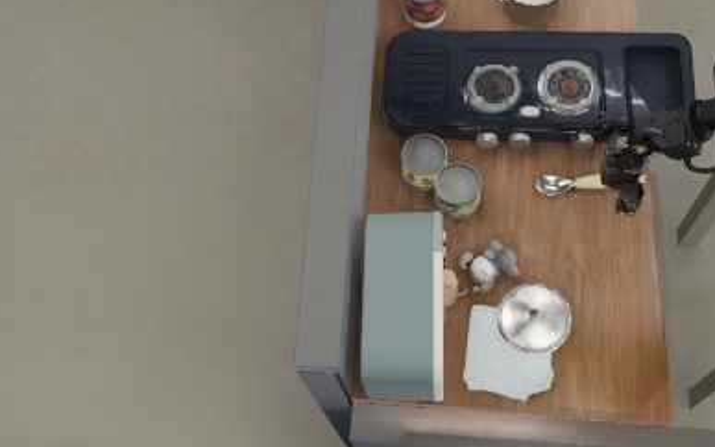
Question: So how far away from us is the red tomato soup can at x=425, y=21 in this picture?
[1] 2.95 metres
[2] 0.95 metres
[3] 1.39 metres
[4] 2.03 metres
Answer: 3

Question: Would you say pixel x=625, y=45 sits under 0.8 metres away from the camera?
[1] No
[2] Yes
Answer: 1

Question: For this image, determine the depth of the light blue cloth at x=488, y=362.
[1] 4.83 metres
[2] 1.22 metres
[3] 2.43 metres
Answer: 2

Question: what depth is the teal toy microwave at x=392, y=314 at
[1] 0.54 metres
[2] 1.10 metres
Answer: 2

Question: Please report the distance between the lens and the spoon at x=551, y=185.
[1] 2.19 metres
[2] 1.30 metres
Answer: 2

